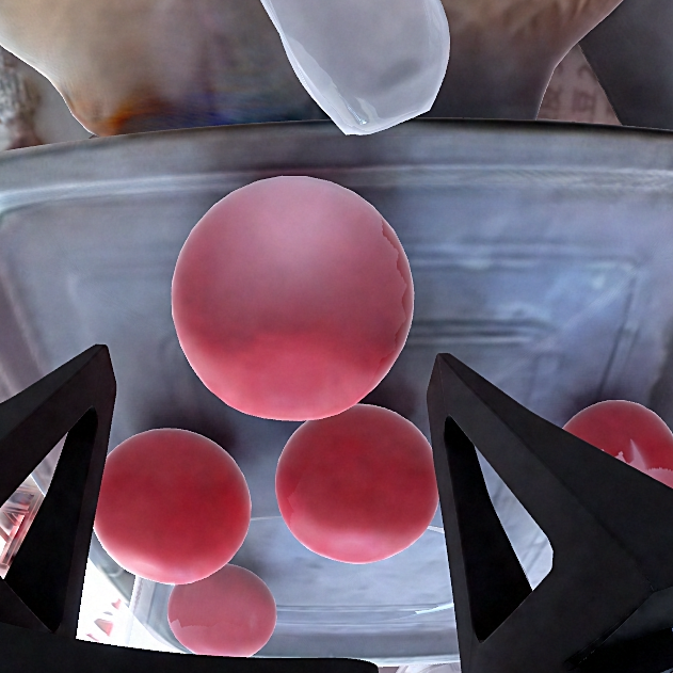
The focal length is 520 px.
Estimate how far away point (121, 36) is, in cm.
15.1
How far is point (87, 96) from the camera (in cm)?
17.8
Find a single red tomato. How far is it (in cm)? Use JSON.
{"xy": [287, 292], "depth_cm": 9.9}
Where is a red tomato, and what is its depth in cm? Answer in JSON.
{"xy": [358, 498], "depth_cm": 14.5}
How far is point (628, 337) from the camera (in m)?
0.163
